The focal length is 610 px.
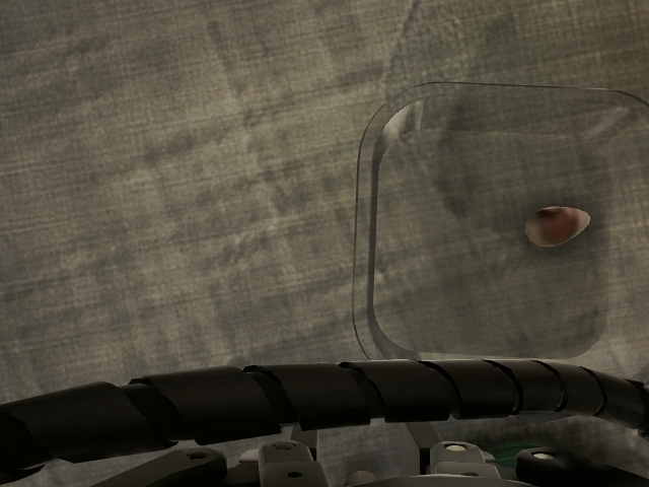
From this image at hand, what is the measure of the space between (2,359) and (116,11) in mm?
121

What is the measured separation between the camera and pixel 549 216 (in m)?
0.189

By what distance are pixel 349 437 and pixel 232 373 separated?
11.4 centimetres

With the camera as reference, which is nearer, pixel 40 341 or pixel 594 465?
pixel 594 465

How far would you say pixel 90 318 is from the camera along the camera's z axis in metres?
0.199

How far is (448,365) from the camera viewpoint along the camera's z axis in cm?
11.4

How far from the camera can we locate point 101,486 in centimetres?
11.6

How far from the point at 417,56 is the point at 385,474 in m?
0.137

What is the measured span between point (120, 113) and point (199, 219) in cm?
4.4

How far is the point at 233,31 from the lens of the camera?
7.93 inches

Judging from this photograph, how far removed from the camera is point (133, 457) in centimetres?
19.8

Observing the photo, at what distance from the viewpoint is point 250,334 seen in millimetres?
199

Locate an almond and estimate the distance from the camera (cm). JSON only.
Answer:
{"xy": [550, 223], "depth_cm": 18.9}

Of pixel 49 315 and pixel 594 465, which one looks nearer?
pixel 594 465

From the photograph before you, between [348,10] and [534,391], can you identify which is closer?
[534,391]

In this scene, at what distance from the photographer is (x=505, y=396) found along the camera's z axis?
117 millimetres

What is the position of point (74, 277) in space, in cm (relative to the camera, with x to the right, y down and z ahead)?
(-8.2, 1.1, 19.9)

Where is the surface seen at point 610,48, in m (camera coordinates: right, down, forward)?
(0.095, -0.065, 0.201)
